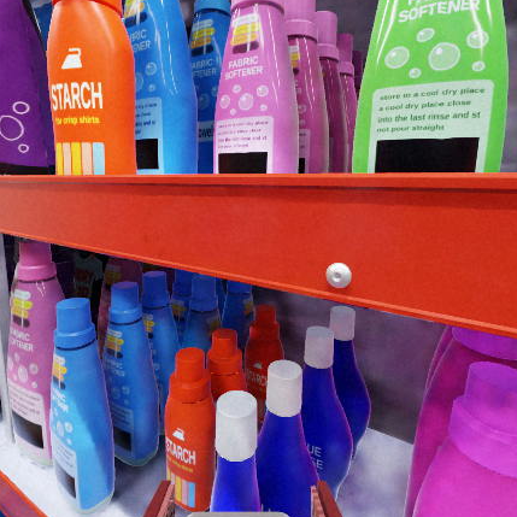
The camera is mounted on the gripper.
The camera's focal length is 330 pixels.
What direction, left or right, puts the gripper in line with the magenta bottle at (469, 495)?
right
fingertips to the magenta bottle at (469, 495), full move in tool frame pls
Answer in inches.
right: 5.3 inches; down: 1.3 inches; forward: 2.5 inches
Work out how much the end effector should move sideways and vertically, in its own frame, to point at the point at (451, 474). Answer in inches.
right: 5.1 inches; down: 1.0 inches
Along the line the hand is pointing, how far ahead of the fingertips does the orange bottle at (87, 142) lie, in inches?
about 2.1 inches
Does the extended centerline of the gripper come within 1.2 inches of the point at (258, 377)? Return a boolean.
false
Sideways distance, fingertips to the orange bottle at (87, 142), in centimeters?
left: 10.3 centimeters
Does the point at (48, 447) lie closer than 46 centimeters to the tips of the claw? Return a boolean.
true
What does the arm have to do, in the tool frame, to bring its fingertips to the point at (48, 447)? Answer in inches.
left: 9.0 inches; down: 3.9 inches; forward: 10.0 inches
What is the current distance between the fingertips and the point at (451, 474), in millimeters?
about 150 millimeters
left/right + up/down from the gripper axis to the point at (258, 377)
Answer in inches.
right: 0.6 inches; down: 1.8 inches
